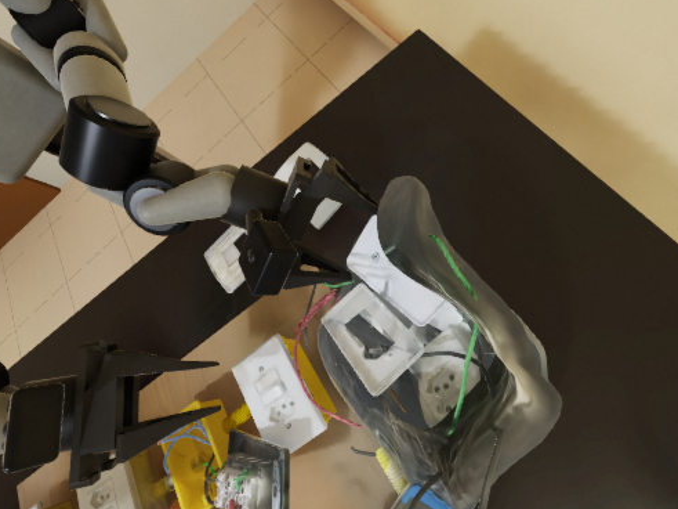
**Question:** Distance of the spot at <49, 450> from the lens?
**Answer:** 185 mm

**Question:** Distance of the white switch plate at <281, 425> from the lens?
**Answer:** 350 mm

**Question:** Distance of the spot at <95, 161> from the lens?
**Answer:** 256 mm

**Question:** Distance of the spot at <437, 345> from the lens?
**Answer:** 326 mm

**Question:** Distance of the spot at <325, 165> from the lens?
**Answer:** 289 mm

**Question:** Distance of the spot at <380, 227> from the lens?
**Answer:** 267 mm

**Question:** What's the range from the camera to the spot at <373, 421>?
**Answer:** 338 mm

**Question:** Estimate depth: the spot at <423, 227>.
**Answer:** 240 mm

